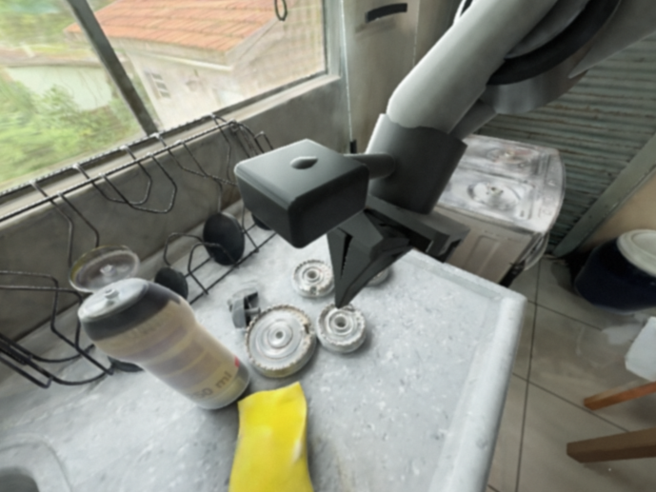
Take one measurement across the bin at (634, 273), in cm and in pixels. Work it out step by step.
Physical size ≈ 36.6 cm
Opposite edges: (626, 232), (644, 310)
Size in the image = sqrt((644 - 626)^2 + (310 - 232)^2) = 80 px
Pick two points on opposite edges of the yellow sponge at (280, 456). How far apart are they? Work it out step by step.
Physical size ≈ 7.2 cm
Opposite edges: (233, 461), (307, 454)
Size in the image = sqrt((307 - 233)^2 + (461 - 454)^2) = 74 px
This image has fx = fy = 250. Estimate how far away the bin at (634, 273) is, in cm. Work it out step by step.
Distance = focal length * physical size / size in the image = 250 * 36.6 / 80 = 114.4 cm
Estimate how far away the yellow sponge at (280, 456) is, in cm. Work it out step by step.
Distance = focal length * physical size / size in the image = 250 * 7.2 / 74 = 24.3 cm
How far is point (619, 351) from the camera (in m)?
1.15
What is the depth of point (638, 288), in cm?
109.3
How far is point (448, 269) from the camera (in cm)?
39.7
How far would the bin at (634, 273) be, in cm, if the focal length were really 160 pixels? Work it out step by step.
Distance = focal length * physical size / size in the image = 160 * 36.6 / 80 = 73.2 cm
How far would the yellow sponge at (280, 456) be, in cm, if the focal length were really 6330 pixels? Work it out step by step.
Distance = focal length * physical size / size in the image = 6330 * 7.2 / 74 = 615.9 cm
